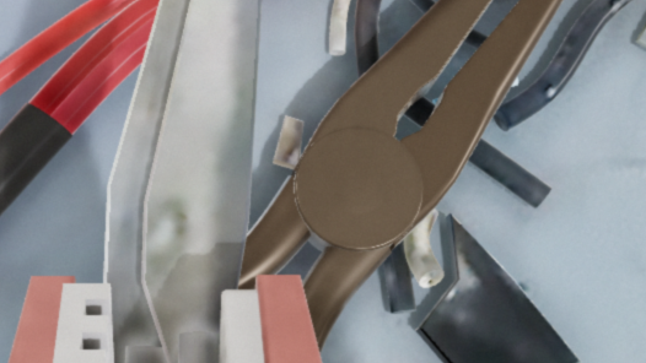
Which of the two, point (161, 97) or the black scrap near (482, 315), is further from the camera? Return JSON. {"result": "black scrap near (482, 315)"}
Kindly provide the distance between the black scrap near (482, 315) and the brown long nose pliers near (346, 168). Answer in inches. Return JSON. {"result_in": 1.1}
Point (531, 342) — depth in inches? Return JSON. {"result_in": 6.1}
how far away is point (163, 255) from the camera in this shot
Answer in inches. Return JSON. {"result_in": 3.9}
